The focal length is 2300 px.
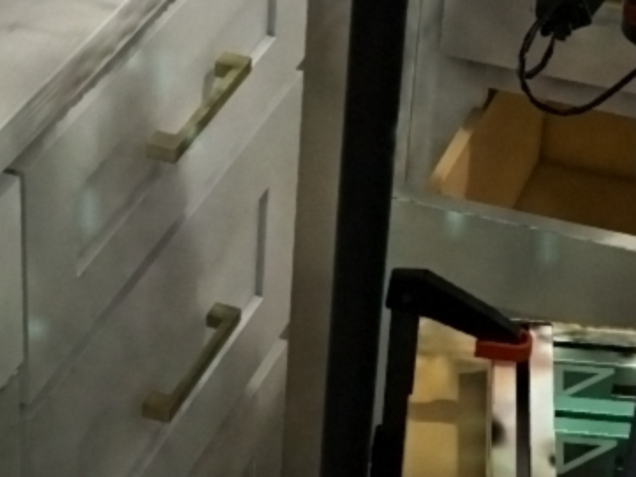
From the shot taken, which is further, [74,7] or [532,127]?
[532,127]

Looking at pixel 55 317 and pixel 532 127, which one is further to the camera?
pixel 532 127

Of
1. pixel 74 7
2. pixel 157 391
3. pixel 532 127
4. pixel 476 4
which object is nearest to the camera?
pixel 74 7

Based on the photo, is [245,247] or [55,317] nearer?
[55,317]

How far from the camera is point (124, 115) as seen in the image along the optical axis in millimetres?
1541

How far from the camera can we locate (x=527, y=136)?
219.3 cm

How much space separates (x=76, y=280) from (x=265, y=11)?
0.369 meters

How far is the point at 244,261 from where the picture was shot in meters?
1.910

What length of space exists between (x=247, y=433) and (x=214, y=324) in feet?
0.715

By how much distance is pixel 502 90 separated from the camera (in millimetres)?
2022

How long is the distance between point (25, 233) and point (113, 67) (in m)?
0.150

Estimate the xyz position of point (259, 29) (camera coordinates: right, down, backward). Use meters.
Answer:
(-0.046, -0.165, -1.806)

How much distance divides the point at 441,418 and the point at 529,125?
80.2 cm

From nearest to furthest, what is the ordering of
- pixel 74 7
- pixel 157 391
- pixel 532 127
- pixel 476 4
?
pixel 74 7
pixel 157 391
pixel 476 4
pixel 532 127

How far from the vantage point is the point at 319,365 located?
7.090 feet

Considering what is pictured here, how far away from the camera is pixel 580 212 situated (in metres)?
2.198

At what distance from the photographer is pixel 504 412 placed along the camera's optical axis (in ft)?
4.492

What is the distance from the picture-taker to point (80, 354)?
5.144 ft

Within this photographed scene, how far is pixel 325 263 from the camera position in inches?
82.72

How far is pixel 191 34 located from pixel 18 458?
33.4 centimetres

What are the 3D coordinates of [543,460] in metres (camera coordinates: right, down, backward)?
(0.131, 0.129, -1.330)

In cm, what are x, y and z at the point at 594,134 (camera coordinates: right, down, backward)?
(27.1, -10.2, -224.6)

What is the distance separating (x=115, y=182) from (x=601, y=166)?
80.3 cm
